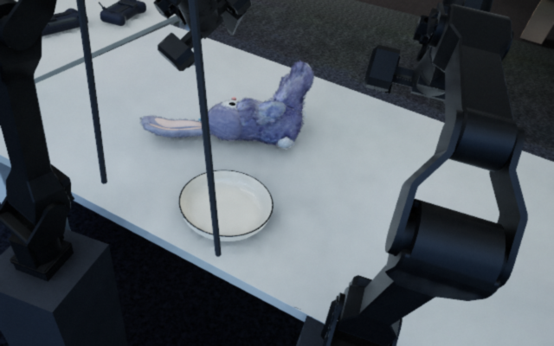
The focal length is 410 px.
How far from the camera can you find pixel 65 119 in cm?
95.4

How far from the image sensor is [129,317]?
54.90 inches

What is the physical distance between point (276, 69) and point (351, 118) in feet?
1.033

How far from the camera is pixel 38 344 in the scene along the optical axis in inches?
27.91

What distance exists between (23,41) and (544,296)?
0.911 metres

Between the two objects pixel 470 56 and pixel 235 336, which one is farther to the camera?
pixel 235 336

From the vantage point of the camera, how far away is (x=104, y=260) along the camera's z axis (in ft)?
2.345

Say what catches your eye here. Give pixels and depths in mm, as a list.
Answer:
- purple rabbit doll (256,118): 912 mm
- dark controller (115,11): 1344 mm

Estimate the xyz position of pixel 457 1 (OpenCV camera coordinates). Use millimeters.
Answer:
(214, -203, 486)

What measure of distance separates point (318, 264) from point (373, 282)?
297mm

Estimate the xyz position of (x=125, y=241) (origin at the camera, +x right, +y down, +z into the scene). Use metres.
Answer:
(-0.599, 0.273, 1.628)

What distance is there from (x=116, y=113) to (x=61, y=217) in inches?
18.15

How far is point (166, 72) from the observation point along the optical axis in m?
1.189

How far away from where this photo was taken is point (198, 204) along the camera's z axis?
0.803 meters

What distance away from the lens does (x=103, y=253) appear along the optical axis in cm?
70.3

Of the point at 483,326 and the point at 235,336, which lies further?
the point at 235,336

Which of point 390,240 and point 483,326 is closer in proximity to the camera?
point 390,240

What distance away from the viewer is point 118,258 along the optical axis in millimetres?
1566
